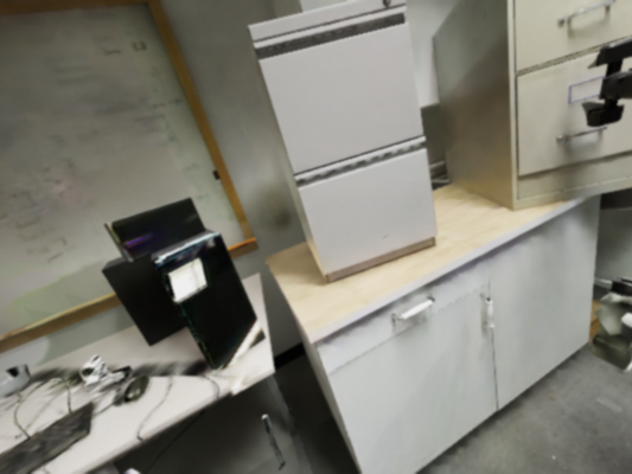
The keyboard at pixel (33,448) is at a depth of 70 centimetres.
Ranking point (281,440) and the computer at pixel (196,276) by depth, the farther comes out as point (281,440).
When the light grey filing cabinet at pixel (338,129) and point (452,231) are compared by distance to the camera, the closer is the light grey filing cabinet at pixel (338,129).
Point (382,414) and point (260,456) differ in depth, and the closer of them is point (382,414).
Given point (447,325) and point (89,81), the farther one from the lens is point (89,81).
